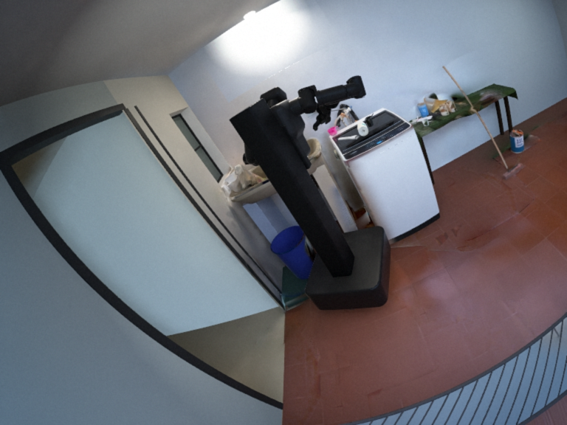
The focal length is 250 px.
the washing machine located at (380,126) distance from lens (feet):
5.7
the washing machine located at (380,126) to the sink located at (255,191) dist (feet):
3.7
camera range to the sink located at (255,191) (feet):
6.7
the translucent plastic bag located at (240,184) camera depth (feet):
6.7
